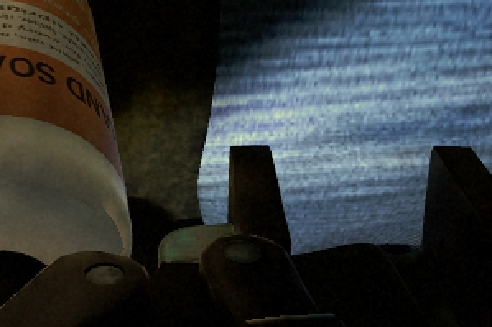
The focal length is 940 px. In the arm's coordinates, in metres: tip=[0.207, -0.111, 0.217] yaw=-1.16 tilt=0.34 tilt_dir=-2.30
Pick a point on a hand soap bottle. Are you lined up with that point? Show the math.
Hand soap bottle: pixel (27, 160)
Where the gripper would land: above the picture
Offset right in the picture ≈ -0.059 m
Offset up in the picture ≈ -0.017 m
Picture right, in the arm's axes = (cos(yaw), sin(yaw)) = (cos(-1.16), sin(-1.16)) = (0.399, -0.917)
Picture up, in the arm's axes = (-sin(yaw), cos(yaw)) = (0.917, 0.399)
Move = offset right * picture right + offset up * picture up = -0.059 * (0.399, -0.917) + (-0.017) * (0.917, 0.399) = (-0.039, 0.047) m
New position = tip + move = (0.207, -0.111) + (-0.039, 0.047) = (0.168, -0.064) m
Length of the move = sqrt((-0.039)^2 + 0.047^2) = 0.061 m
Lined up (within 0.02 m)? 0.061 >= 0.02, so no
